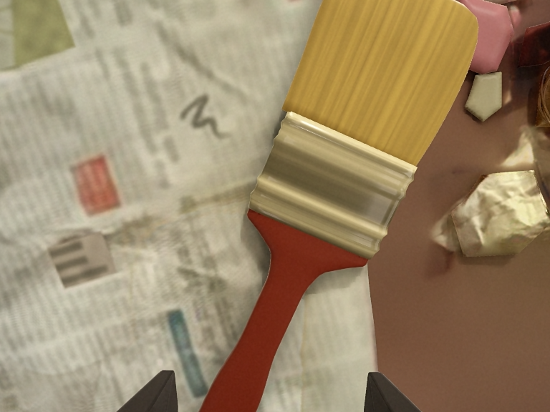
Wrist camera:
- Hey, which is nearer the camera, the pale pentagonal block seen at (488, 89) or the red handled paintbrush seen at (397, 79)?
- the red handled paintbrush
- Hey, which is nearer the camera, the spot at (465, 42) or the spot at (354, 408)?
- the spot at (465, 42)
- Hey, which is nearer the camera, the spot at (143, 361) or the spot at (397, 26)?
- the spot at (397, 26)
